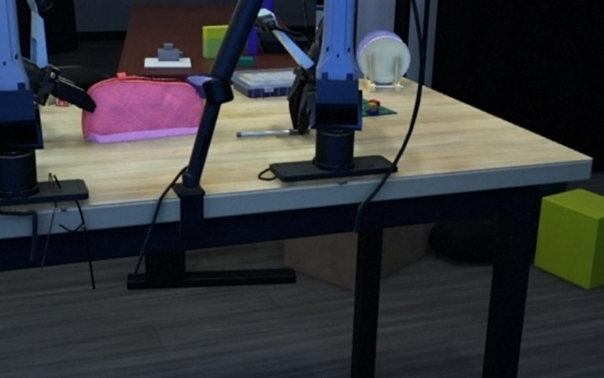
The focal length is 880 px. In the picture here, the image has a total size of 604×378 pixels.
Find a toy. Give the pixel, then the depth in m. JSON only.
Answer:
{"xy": [372, 109], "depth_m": 1.849}

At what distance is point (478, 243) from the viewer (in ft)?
10.985

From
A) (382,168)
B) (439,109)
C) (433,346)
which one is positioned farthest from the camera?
(433,346)

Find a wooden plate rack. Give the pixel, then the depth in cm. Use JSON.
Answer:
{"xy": [395, 87], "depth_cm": 206.1}

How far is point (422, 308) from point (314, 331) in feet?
1.373

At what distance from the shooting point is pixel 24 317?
2.886 m

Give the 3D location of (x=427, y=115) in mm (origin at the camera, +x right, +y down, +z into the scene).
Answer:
(264, -155, 1861)

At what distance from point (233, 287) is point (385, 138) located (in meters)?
1.593

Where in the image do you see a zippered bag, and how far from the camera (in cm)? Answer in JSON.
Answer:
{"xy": [140, 113], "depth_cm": 161.0}

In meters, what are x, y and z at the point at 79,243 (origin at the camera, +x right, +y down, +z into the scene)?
(-0.338, 0.083, 1.343)

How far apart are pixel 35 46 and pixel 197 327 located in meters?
1.484

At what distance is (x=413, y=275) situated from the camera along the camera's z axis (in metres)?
3.295

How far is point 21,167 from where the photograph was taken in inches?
48.49

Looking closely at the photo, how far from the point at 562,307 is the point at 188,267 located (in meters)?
1.355

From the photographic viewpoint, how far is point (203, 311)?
2.964 meters

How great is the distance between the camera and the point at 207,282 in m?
3.137

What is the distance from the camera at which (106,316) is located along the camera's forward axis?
9.554 ft

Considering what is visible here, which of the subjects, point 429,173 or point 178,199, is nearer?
point 178,199

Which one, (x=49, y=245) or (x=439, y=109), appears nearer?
(x=49, y=245)

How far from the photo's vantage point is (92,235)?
4.416 feet
